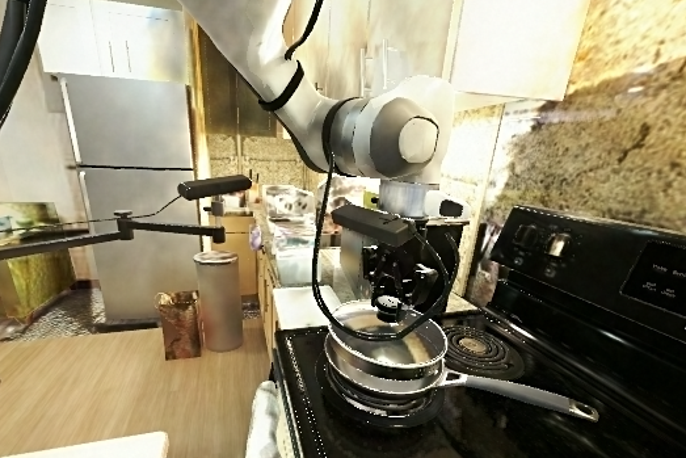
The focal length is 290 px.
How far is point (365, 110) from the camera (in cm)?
33.2
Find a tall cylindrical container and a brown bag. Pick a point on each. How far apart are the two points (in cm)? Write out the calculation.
Tall cylindrical container: pixel (213, 276), depth ≈ 180.6 cm
Brown bag: pixel (180, 306), depth ≈ 182.8 cm
Offset across the image ≈ 28.4 cm
Depth offset = 182.8 - 180.6 = 2.2 cm
Distance = √(offset across the image² + depth offset²) = √(28.4² + 2.2²) = 28.5 cm
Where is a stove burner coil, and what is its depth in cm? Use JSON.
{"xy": [472, 345], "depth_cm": 63.0}
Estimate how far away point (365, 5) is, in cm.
90.8
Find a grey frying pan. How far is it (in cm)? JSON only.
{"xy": [434, 383], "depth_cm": 46.0}
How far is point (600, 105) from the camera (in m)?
0.61
